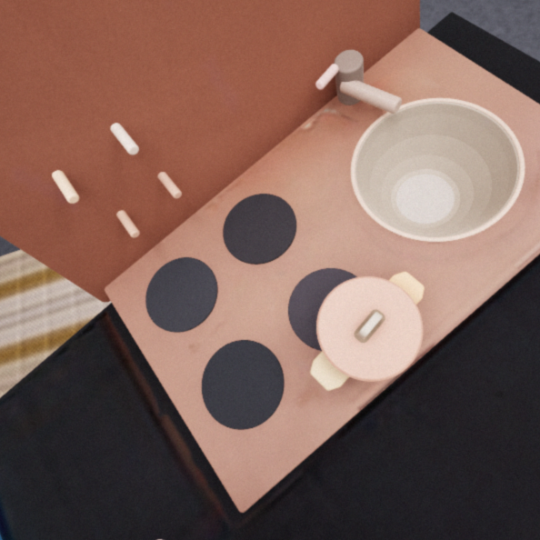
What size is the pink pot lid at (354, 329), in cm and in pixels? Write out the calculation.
True span ≈ 9.7 cm
Endpoints: (316, 329), (422, 329)
Apparent span = 422 - 316 = 106 px
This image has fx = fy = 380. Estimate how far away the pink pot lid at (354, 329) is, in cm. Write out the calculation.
Depth = focal length · true span / apparent span = 380 · 9.7 / 106 = 34.8 cm
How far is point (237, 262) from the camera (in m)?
0.498
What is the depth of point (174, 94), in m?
0.383
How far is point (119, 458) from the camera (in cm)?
49.0
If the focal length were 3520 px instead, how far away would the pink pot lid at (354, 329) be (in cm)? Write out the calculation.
Depth = focal length · true span / apparent span = 3520 · 9.7 / 106 = 322.1 cm
